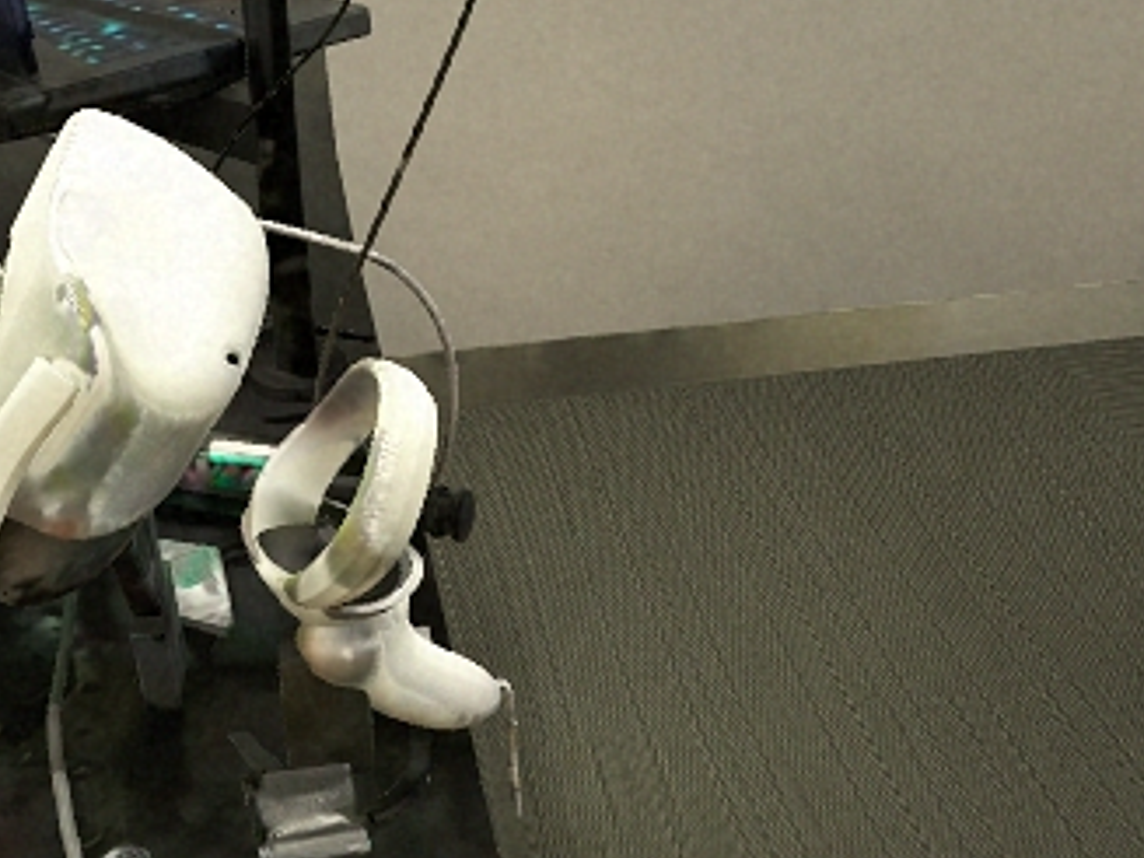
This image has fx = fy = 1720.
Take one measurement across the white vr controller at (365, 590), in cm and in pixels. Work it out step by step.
Actual size ≈ 12.4 cm
Edges: (323, 399), (394, 717)
Size in pixels = √((394 − 323)² + (717 − 399)²) = 326 px
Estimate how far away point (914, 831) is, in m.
1.833
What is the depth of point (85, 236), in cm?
55.7
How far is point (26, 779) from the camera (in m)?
0.663
